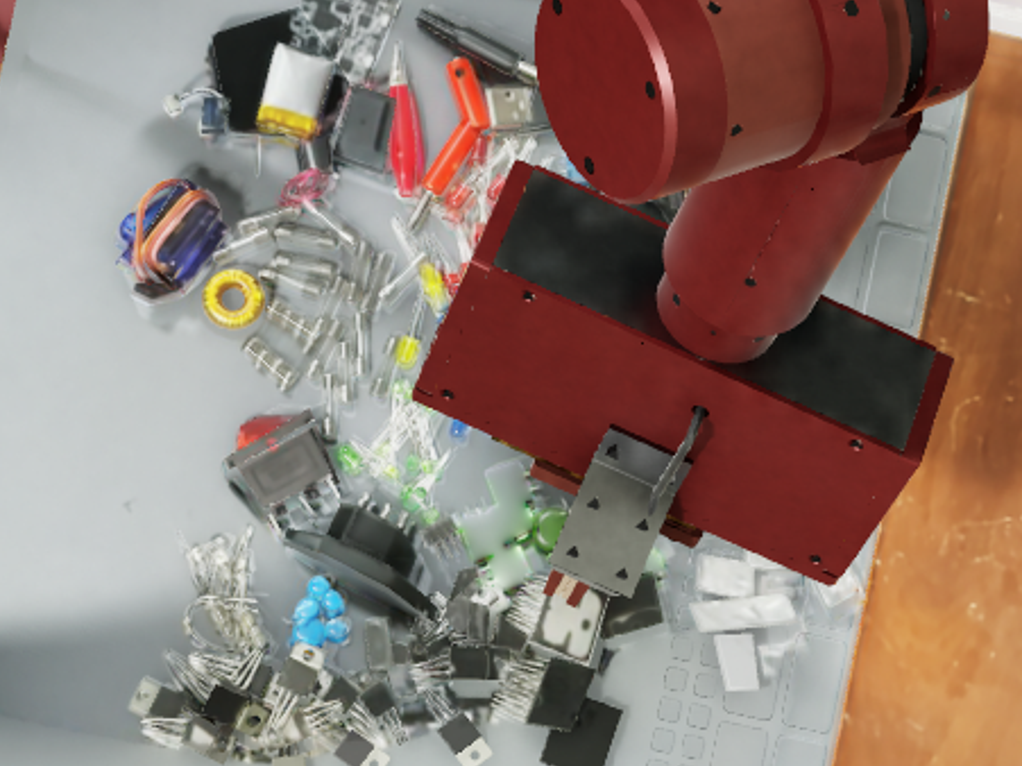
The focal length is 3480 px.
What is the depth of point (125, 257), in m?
1.125
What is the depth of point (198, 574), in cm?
113.3
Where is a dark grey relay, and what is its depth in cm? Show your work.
Position in the image: (361, 112)
Endpoints: (356, 167), (378, 93)
Size in pixels = sqrt((378 - 356)**2 + (167 - 93)**2) = 77 px
True size ~ 2.5 cm
Distance = focal length * true size / size in pixels = 3480 * 2.5 / 77 = 113.0 cm
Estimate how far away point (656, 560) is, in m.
1.153
